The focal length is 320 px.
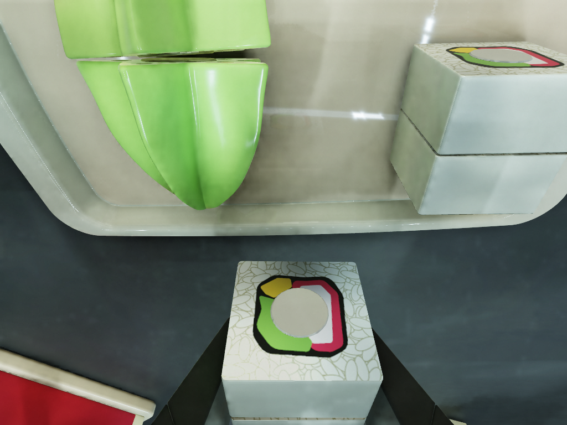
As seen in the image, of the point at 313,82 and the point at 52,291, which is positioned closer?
the point at 313,82

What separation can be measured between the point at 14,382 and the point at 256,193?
23.2 centimetres

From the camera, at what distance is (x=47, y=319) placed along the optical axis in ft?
0.69

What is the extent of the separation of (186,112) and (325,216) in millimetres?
81

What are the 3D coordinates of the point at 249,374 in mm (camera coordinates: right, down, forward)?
(-8, 38, 75)

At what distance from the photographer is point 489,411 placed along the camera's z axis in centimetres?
30.1

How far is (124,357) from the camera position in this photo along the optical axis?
9.41 inches

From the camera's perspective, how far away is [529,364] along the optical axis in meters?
0.25

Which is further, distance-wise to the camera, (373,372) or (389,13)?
(389,13)

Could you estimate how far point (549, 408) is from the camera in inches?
11.66

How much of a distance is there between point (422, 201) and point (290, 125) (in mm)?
56

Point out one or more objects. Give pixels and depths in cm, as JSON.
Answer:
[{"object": "white small box", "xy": [297, 314], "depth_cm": 8.8}, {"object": "white block", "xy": [502, 118], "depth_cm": 8.5}]

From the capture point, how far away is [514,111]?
3.30 inches

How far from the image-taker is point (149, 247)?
0.556 ft

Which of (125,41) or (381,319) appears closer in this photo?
(125,41)

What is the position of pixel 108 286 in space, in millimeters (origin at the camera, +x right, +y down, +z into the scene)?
(-102, 43, 189)

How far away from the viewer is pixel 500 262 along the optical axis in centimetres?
17.7

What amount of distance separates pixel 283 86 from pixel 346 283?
0.235 ft
